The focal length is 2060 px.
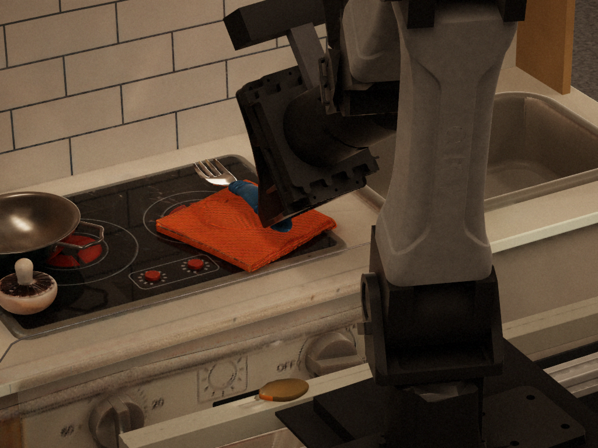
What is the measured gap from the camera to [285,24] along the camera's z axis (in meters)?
1.484

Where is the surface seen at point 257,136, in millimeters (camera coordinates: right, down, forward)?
(-30, -65, 1517)

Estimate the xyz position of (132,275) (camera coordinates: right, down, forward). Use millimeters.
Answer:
(-128, 40, 1589)

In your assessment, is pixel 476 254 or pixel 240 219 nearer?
pixel 476 254

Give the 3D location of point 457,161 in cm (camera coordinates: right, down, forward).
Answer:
(9.2, -3.6, 119.7)

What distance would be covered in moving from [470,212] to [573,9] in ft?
2.167

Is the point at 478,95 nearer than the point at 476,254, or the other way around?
the point at 478,95

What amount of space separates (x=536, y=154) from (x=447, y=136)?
714 mm

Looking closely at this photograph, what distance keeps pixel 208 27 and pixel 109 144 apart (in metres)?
0.131

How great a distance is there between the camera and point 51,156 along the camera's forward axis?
1.733 metres

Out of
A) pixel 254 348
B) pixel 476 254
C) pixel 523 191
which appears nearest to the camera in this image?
pixel 476 254

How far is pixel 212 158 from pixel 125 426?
328mm

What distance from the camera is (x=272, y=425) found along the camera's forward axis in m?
1.434

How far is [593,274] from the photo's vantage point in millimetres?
1717

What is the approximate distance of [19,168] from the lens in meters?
1.722

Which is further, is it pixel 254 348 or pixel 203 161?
pixel 203 161

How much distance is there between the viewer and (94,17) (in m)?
1.697

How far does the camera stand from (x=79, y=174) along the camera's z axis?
1751 mm

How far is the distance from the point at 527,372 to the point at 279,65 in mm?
483

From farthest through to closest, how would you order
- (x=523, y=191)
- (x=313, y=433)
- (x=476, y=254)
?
(x=523, y=191) → (x=313, y=433) → (x=476, y=254)

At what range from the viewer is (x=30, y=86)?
5.561 feet

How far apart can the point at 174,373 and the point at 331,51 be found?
12.26 inches

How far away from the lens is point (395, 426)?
4.281 feet
